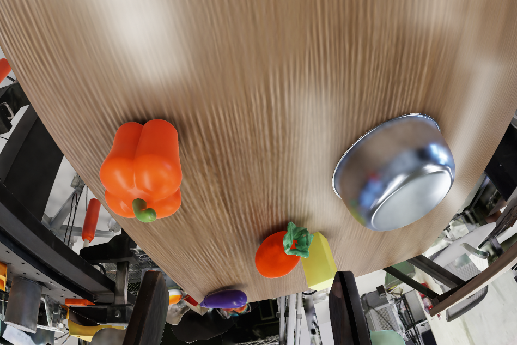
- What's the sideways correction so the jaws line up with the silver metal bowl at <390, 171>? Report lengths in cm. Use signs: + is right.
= 10.0
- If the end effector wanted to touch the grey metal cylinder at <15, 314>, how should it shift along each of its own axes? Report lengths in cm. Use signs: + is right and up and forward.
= [-27.1, -17.1, 1.8]
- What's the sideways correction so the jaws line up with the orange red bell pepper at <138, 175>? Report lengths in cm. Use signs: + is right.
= -5.5
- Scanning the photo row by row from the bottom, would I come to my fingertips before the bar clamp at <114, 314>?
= no
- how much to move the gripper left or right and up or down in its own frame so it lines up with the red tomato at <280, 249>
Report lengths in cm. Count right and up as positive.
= [2.7, -11.6]
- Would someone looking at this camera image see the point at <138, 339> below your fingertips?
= yes
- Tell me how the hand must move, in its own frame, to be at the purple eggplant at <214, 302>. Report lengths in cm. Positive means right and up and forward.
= [-6.0, -29.3, 15.8]
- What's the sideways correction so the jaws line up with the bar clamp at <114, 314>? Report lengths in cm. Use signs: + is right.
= -17.3
